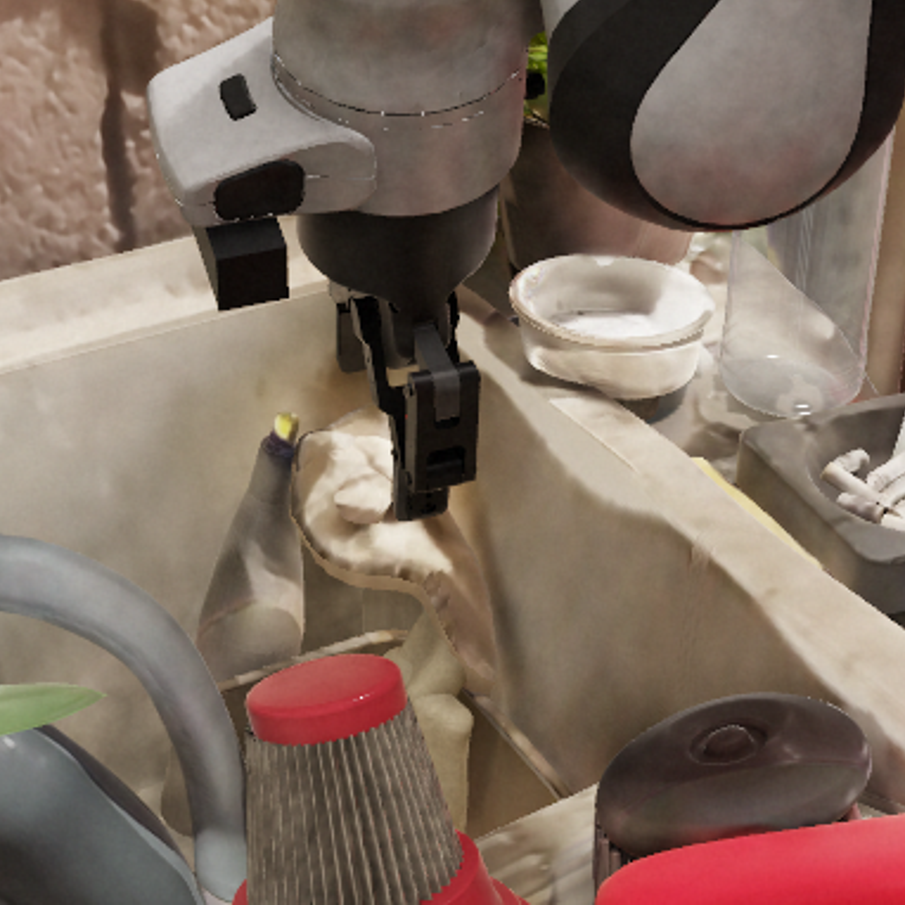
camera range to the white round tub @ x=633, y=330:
81 cm.
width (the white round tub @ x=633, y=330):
8 cm.
